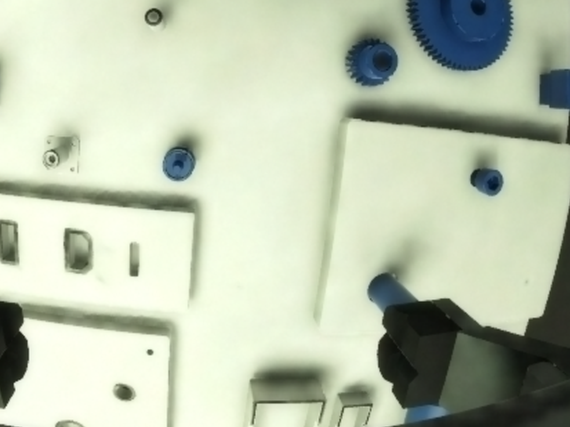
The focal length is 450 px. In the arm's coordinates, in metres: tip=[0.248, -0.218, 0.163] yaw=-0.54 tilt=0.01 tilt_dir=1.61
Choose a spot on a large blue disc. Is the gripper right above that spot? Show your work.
Large blue disc: at (449, 31)
Going straight down, the gripper lands at: (203, 204)
Offset right in the picture ≈ 0.118 m
Offset up in the picture ≈ 0.088 m
Picture right, in the arm's axes = (cos(yaw), sin(yaw)) = (cos(-0.54), sin(-0.54)) = (0.858, -0.514)
Picture up, in the arm's axes = (-sin(yaw), cos(yaw)) = (0.514, 0.858)
Move = offset right · picture right + offset up · picture up = 0.118 · (0.858, -0.514) + 0.088 · (0.514, 0.858) = (0.146, 0.015) m
New position = tip + move = (0.248, -0.218) + (0.146, 0.015) = (0.394, -0.203) m
Distance to move = √(0.146² + 0.015²) = 0.147 m
Lined up (within 0.02 m)? 0.147 ≥ 0.02, so no
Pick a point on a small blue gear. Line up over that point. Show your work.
Small blue gear: at (371, 71)
Going straight down, the gripper lands at: (203, 204)
Offset right in the picture ≈ 0.072 m
Offset up in the picture ≈ 0.064 m
Picture right, in the arm's axes = (cos(yaw), sin(yaw)) = (cos(-0.54), sin(-0.54)) = (0.858, -0.514)
Picture up, in the arm's axes = (-sin(yaw), cos(yaw)) = (0.514, 0.858)
Move = offset right · picture right + offset up · picture up = 0.072 · (0.858, -0.514) + 0.064 · (0.514, 0.858) = (0.095, 0.018) m
New position = tip + move = (0.248, -0.218) + (0.095, 0.018) = (0.343, -0.200) m
Distance to move = √(0.095² + 0.018²) = 0.097 m
Lined up already (within 0.02 m)? 0.097 ≥ 0.02, so no
